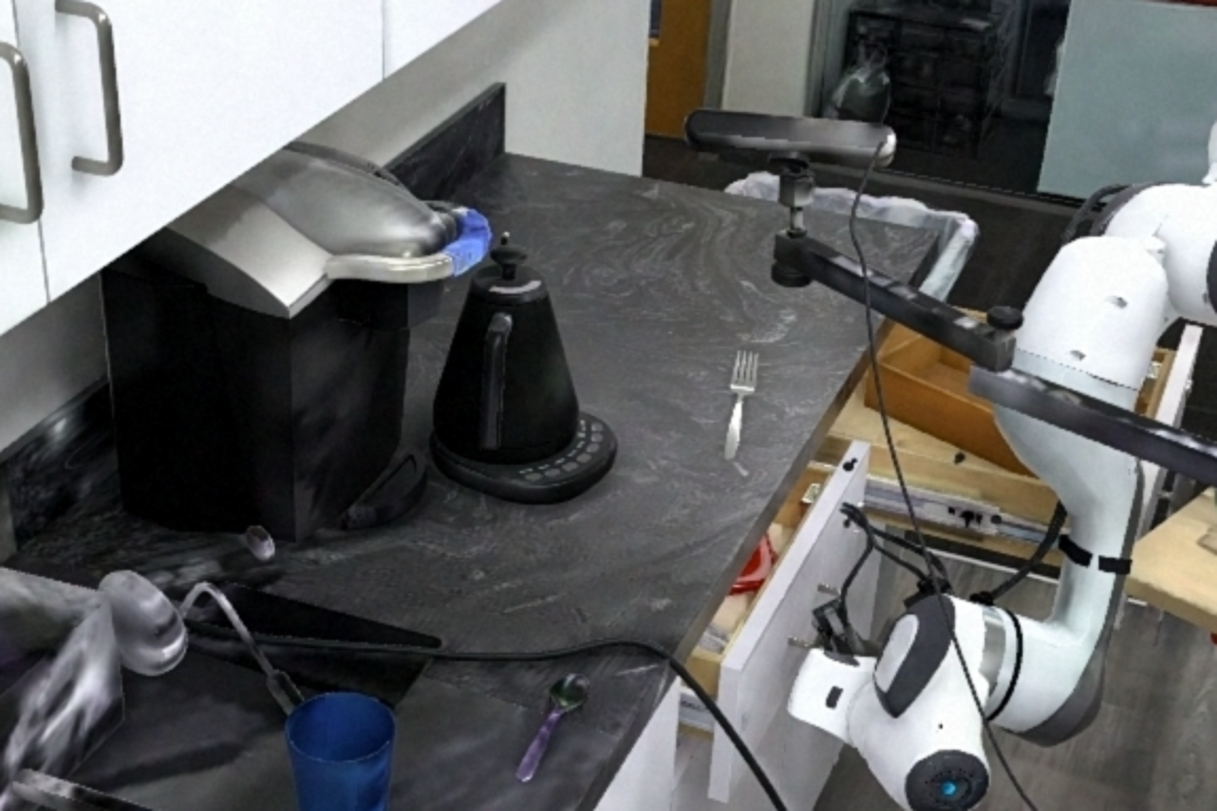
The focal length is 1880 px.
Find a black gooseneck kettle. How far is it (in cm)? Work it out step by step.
Pixel: (503, 387)
Endpoints: (506, 304), (506, 464)
Span in pixels = 464 − 304 = 160 px
True span ≈ 15.9 cm
Distance from the camera = focal length × true span ÷ span in pixels = 1880 × 15.9 ÷ 160 = 186.8 cm
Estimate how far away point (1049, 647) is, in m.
1.563
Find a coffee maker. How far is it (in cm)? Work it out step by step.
Pixel: (275, 294)
Endpoints: (223, 531), (323, 146)
Span in pixels = √((323 − 223)² + (531 − 146)²) = 398 px
True span ≈ 37.3 cm
Distance from the camera = focal length × true span ÷ span in pixels = 1880 × 37.3 ÷ 398 = 176.2 cm
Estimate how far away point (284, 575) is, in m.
1.723
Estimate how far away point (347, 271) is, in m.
1.624
